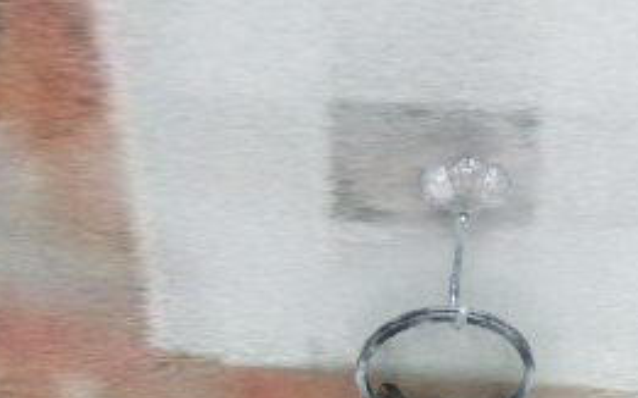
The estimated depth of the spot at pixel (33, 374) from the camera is 7.7 inches.
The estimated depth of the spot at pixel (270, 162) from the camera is 6.4 inches.
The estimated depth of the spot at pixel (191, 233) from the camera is 6.8 inches.
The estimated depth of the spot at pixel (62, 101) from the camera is 6.3 inches.
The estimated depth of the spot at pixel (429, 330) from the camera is 7.2 inches.
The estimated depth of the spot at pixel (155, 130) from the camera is 6.3 inches.
